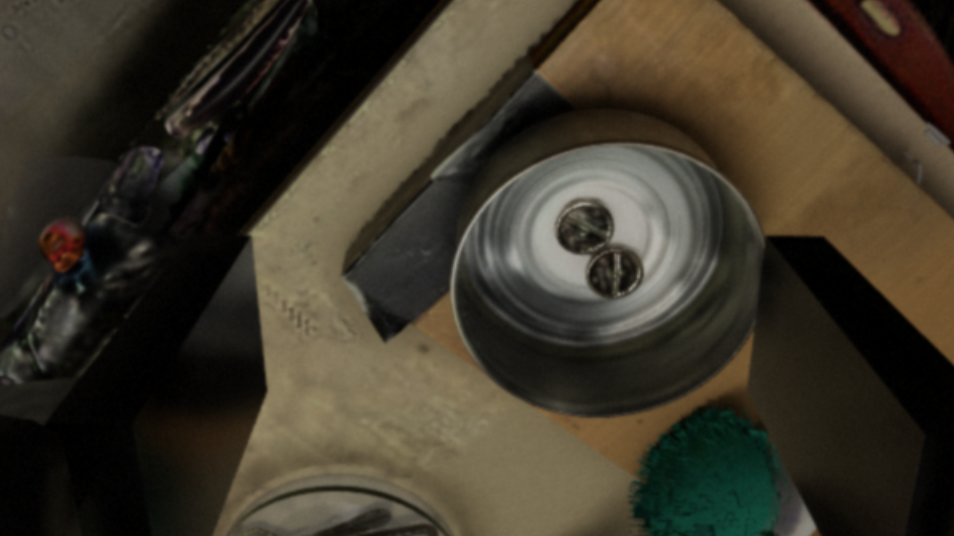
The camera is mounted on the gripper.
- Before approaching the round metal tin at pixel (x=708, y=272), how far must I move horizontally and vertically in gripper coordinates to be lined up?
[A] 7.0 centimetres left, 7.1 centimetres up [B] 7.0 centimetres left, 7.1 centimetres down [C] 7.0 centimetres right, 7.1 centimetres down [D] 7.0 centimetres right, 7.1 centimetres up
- [C] 7.0 centimetres right, 7.1 centimetres down
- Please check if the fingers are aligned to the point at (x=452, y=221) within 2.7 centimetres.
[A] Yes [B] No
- [B] No
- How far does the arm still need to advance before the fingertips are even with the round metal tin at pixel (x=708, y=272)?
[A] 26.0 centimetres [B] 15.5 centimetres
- [B] 15.5 centimetres
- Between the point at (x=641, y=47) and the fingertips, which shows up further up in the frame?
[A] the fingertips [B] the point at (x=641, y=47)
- [B] the point at (x=641, y=47)
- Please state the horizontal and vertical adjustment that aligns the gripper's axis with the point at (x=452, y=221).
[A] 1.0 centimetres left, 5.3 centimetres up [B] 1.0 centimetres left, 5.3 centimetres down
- [B] 1.0 centimetres left, 5.3 centimetres down
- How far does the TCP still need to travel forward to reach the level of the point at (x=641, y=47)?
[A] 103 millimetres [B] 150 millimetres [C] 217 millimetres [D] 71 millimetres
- [B] 150 millimetres
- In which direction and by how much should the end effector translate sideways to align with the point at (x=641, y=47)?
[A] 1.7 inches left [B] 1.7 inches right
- [B] 1.7 inches right
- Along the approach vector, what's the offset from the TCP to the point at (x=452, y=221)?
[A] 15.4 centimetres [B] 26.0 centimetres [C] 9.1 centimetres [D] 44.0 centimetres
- [A] 15.4 centimetres
